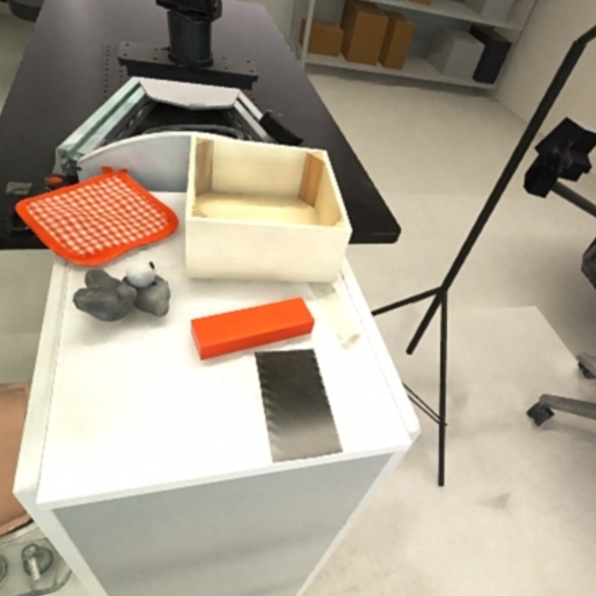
Prompt: Where along the depth axis is the surface at [587, 415], counting from the camera, in centimeters? Answer in a sentence.
Response: Seen from the camera, the surface at [587, 415] lies at a depth of 125.5 centimetres.

Prompt: Depth to the red checkered potholder at pixel [104, 220], please. Report lengths in centimeters. Answer in a sentence.
Response: Looking through the camera, the red checkered potholder at pixel [104, 220] is about 40.6 centimetres away.

Prompt: Which is closer: the grey plushy at pixel [155, 295], the surface at [34, 221]? Answer in a sentence.
Response: Of the surface at [34, 221] and the grey plushy at pixel [155, 295], the one nearer the lens is the grey plushy at pixel [155, 295].

Prompt: Tell me the distance from the viewpoint to the red block at pixel [268, 321]. Report lengths in centimeters. Answer in a sentence.
Response: The camera sees the red block at pixel [268, 321] at a depth of 34.2 centimetres.

